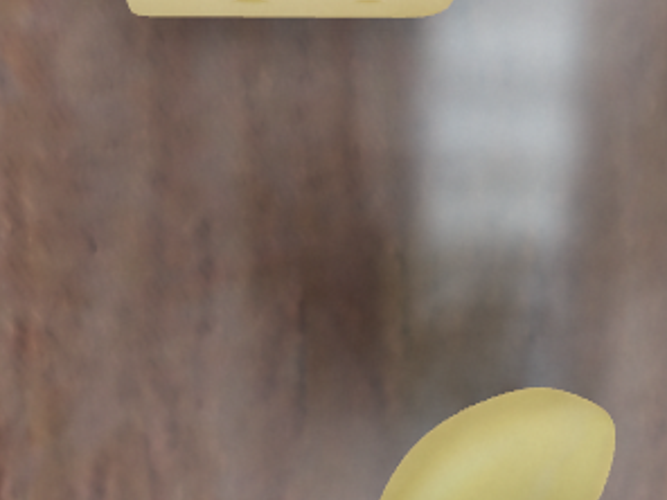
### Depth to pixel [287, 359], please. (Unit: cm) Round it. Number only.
22

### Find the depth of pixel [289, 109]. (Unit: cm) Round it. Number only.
20

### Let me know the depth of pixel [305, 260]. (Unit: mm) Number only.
212

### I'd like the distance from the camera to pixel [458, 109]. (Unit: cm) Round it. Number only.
20

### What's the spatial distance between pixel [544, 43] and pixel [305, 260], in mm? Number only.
44

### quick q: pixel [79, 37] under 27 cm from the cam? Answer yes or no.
Yes.

